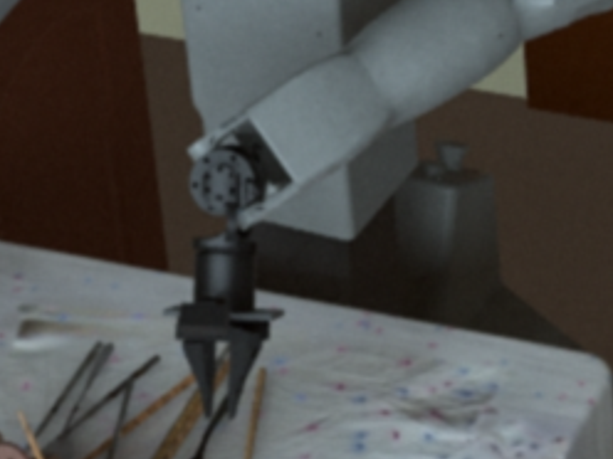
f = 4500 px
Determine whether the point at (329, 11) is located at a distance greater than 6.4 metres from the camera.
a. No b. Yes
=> a. No
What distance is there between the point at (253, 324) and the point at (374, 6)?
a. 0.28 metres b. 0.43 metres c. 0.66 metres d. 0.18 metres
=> b. 0.43 metres
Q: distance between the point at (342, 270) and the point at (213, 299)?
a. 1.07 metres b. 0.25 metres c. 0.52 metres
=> c. 0.52 metres
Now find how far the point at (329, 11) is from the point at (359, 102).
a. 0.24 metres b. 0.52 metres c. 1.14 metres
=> a. 0.24 metres
